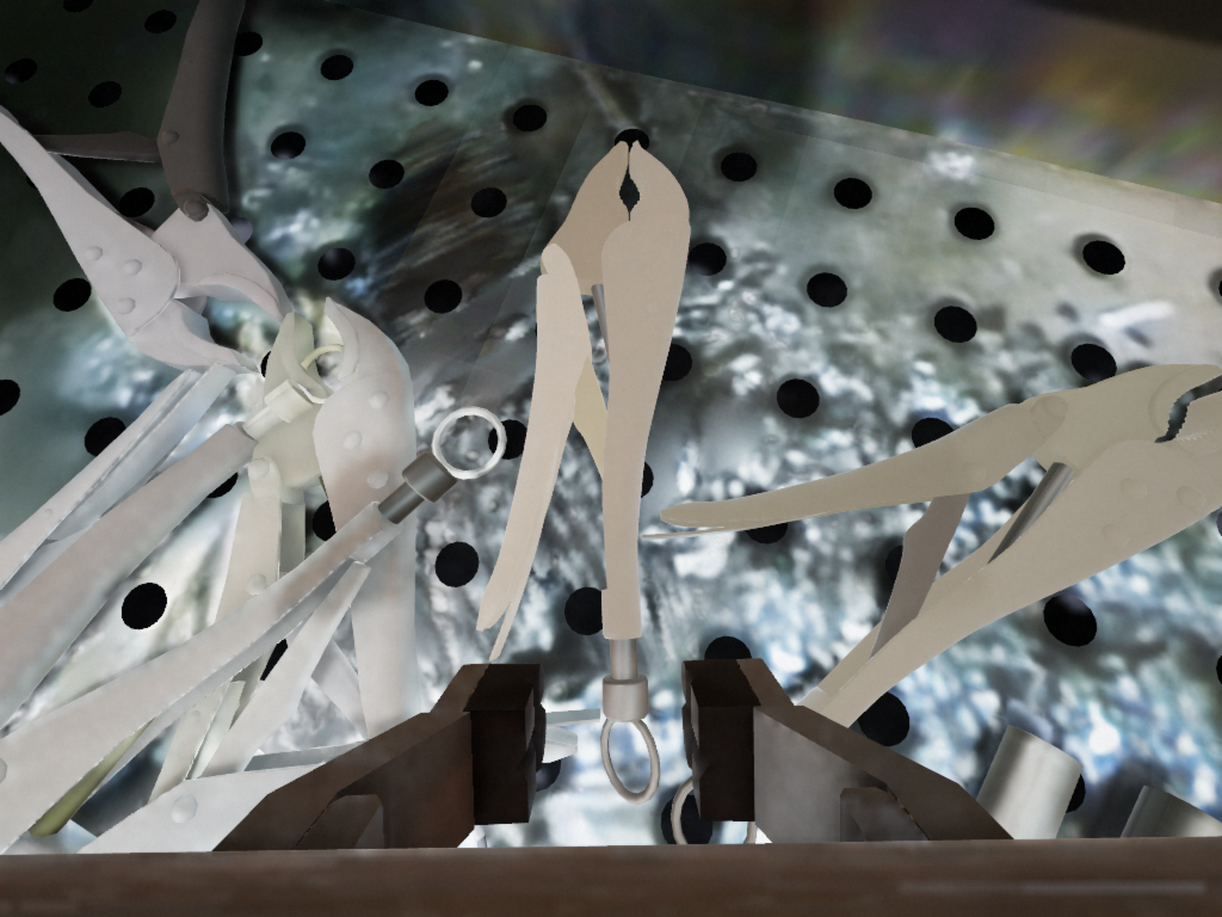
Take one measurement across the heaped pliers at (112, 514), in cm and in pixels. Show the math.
Real size ≈ 3.6 cm
Edges: (75, 477), (151, 552)
Apparent size = sqrt((151 - 75)^2 + (552 - 477)^2) = 107 px
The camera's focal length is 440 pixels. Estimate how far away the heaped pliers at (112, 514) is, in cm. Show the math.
Depth = focal length * real size / apparent size = 440 * 3.6 / 107 = 14.8 cm
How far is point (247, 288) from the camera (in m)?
0.173
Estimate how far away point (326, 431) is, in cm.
15.7
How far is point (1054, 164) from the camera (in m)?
0.192
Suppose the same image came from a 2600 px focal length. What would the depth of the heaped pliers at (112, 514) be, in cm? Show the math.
Depth = focal length * real size / apparent size = 2600 * 3.6 / 107 = 87.5 cm
